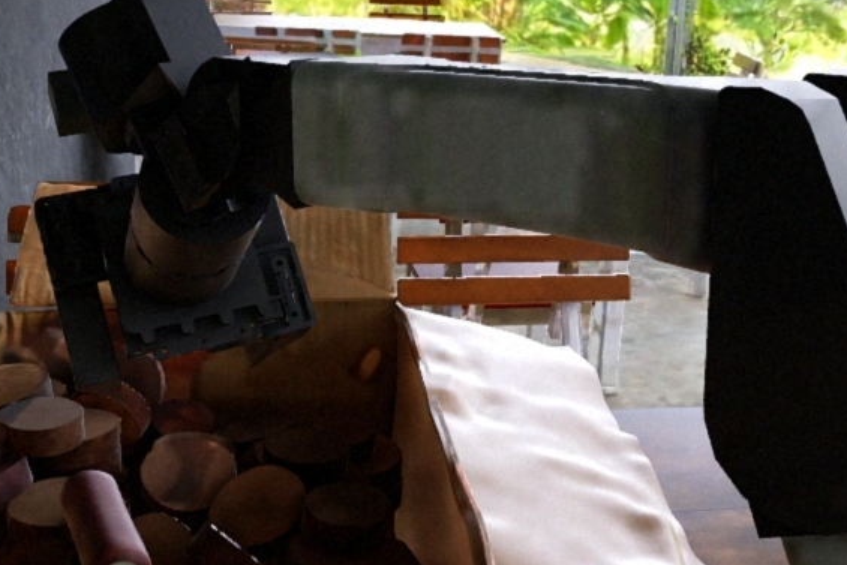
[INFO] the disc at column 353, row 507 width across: 2.1 inches
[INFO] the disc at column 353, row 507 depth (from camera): 26.6 inches
